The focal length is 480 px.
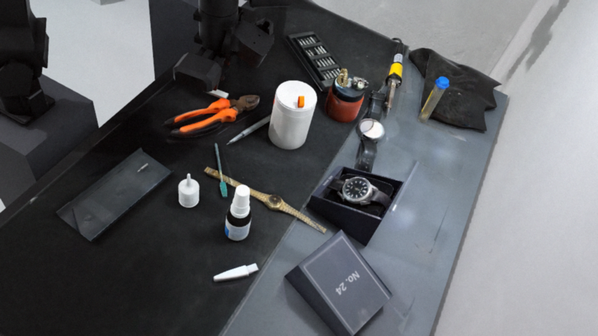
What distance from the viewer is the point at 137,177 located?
707 millimetres

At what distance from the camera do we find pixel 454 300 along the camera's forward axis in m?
0.643

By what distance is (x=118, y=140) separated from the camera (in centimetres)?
74.3

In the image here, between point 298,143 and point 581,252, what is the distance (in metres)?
0.480

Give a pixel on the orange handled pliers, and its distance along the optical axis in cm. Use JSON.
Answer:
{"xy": [224, 115], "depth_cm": 79.2}

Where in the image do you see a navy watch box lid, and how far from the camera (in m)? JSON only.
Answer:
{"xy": [336, 265], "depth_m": 0.623}

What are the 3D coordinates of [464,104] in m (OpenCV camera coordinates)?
(0.309, -0.119, 0.894)

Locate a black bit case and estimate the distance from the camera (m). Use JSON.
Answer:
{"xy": [310, 43], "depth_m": 0.954}

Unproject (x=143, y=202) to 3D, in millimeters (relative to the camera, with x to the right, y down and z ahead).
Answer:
(-223, 50, 685)

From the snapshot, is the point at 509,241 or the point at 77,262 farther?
the point at 77,262

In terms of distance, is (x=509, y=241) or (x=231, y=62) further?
(x=231, y=62)

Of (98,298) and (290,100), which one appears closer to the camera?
(98,298)

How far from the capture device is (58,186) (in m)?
0.677

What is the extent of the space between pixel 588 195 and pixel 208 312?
0.443 m

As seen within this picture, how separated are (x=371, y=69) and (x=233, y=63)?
0.895 feet

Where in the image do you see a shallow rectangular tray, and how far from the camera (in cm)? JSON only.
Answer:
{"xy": [113, 186], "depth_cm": 68.9}

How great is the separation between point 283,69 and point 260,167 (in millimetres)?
241

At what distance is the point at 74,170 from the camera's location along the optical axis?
0.698m

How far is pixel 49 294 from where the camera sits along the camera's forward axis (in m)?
0.587

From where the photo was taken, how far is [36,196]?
0.661 m

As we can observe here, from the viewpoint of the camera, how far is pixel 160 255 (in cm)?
64.2
